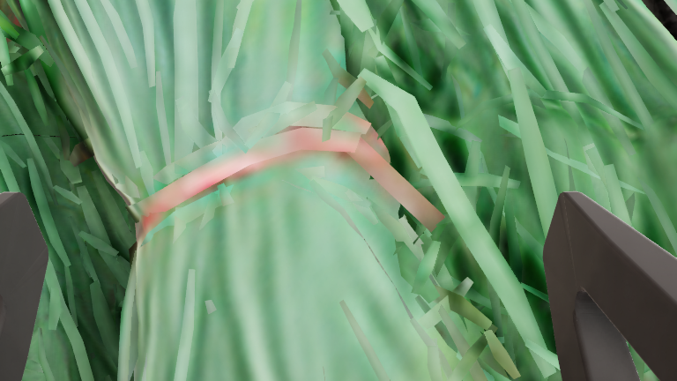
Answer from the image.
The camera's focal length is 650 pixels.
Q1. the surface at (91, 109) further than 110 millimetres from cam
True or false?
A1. true

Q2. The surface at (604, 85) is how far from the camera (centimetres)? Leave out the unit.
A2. 19.1

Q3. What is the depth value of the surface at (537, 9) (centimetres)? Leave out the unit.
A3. 19.6

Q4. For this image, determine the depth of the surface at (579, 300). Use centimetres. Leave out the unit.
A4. 9.2

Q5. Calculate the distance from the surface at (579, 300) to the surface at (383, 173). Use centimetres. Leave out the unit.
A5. 10.5

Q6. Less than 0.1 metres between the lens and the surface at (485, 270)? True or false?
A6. false

